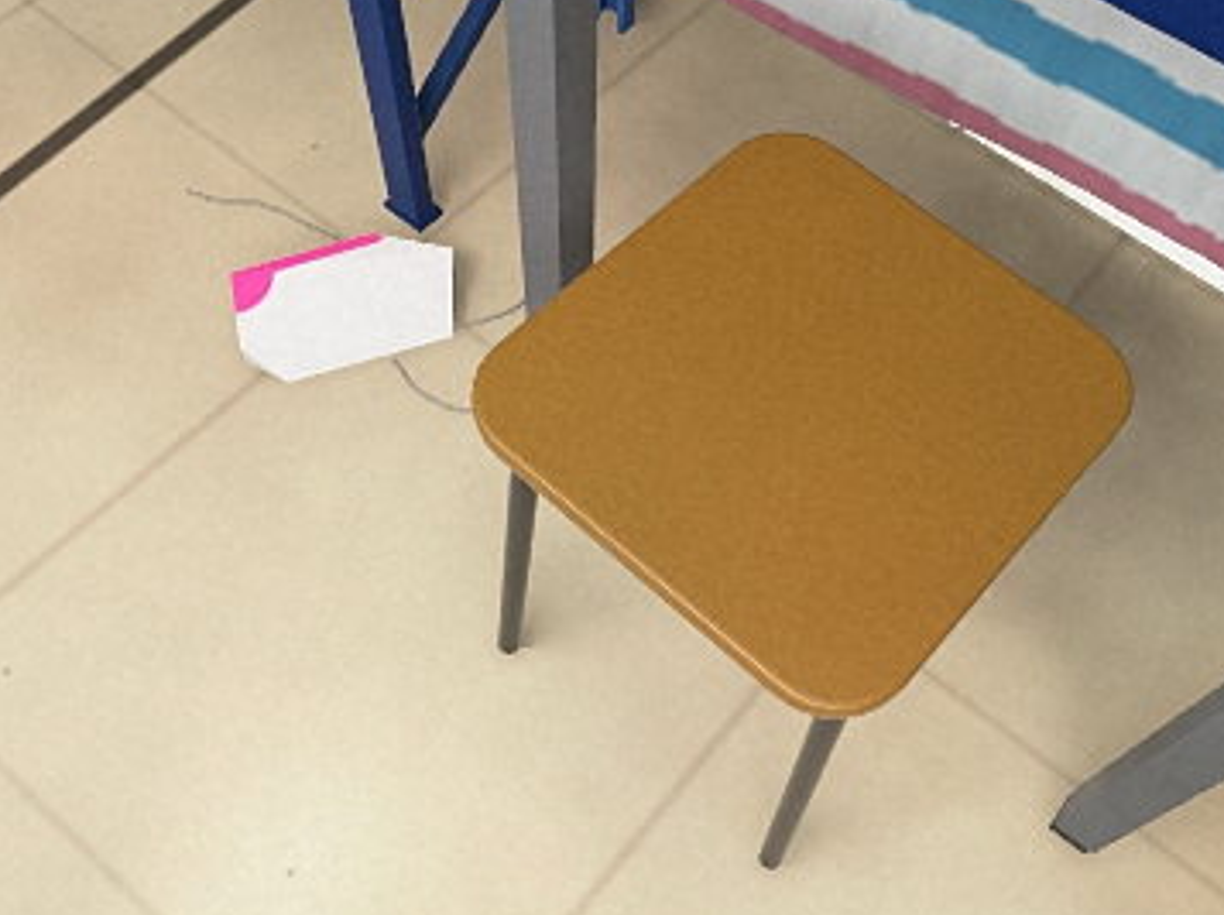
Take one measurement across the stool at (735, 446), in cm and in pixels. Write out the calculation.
Real size ≈ 33.5 cm
Edge pixels: (550, 301), (959, 621)
Size in the image = √((959 - 550)² + (621 - 301)²) = 519 px
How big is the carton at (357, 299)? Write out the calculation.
Real size ≈ 22.7 cm
Edge pixels: (240, 332), (455, 272)
Size in the image = √((455 - 240)² + (332 - 272)²) = 223 px
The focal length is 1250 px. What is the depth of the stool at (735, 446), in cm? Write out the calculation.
Distance from the camera = focal length · real size / size in the image = 1250 · 33.5 / 519 = 80.7 cm
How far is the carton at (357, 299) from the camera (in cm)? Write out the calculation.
Distance from the camera = focal length · real size / size in the image = 1250 · 22.7 / 223 = 127.2 cm
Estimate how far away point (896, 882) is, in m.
1.106
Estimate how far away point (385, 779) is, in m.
1.112
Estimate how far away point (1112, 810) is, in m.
1.031
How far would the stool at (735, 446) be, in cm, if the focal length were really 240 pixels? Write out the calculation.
Distance from the camera = focal length · real size / size in the image = 240 · 33.5 / 519 = 15.5 cm
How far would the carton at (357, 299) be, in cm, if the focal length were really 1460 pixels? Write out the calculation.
Distance from the camera = focal length · real size / size in the image = 1460 · 22.7 / 223 = 148.6 cm
